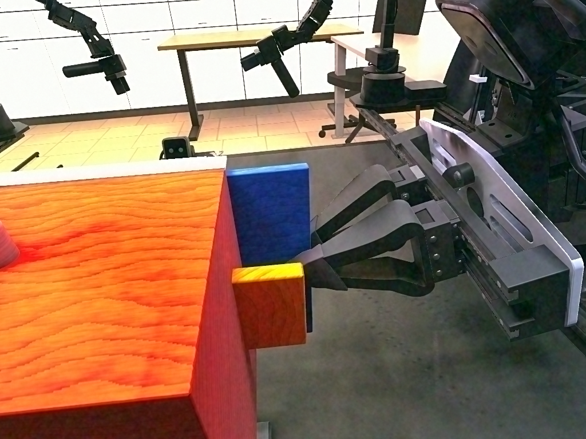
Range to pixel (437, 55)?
approximately 1720 millimetres
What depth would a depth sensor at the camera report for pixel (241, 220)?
approximately 188 millimetres
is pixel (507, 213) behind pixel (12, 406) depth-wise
yes
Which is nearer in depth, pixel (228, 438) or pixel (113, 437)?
pixel (113, 437)
